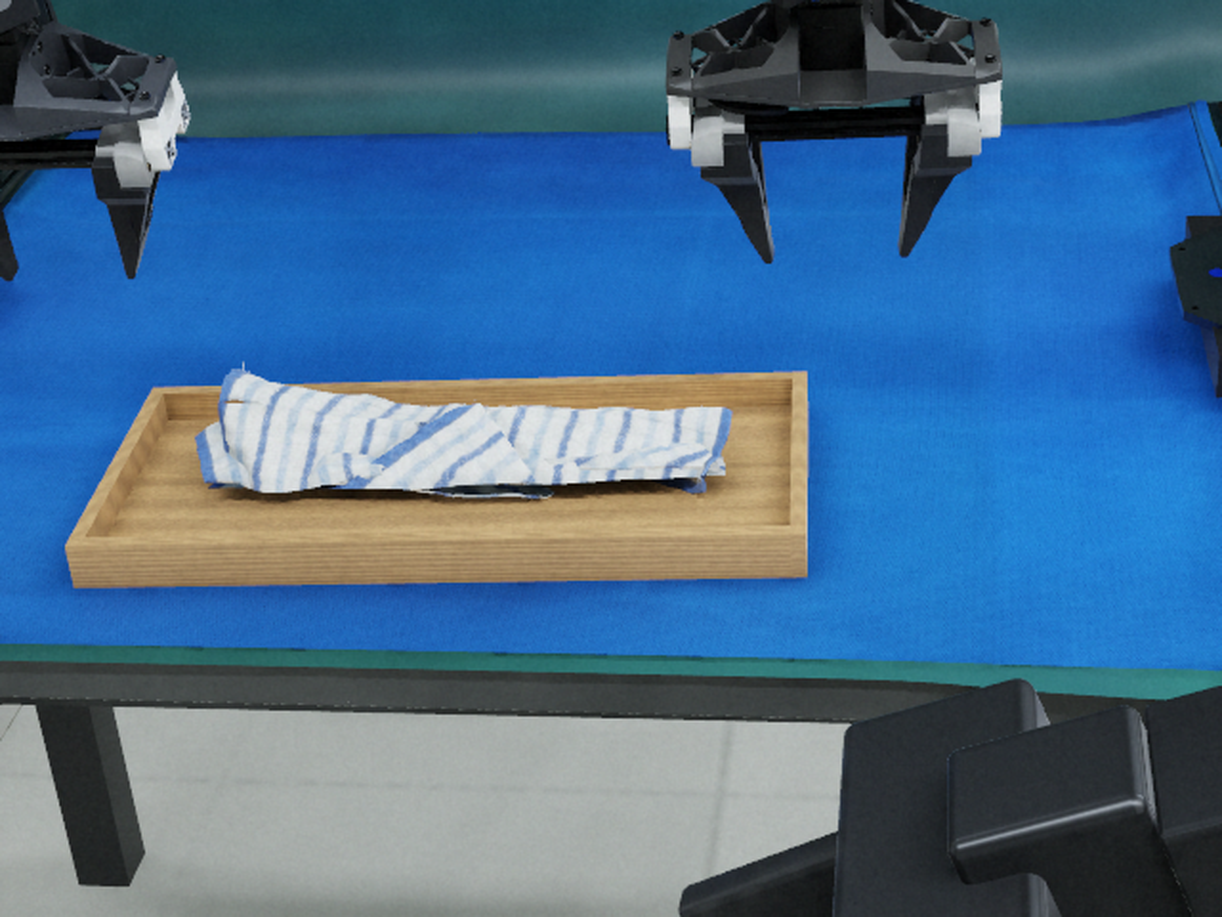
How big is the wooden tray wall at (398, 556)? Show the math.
Actual size ≈ 36.1 cm
Edges: (68, 562), (790, 551)
Size in pixels = √((790 - 68)² + (562 - 551)²) = 722 px
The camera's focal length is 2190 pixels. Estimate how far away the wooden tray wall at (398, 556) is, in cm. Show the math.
Depth = focal length × actual size / size in pixels = 2190 × 36.1 / 722 = 109.5 cm
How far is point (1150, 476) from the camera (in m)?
1.129
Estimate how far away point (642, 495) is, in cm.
113.2
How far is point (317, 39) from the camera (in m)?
1.649
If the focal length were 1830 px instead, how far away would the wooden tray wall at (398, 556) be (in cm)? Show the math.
Depth = focal length × actual size / size in pixels = 1830 × 36.1 / 722 = 91.5 cm
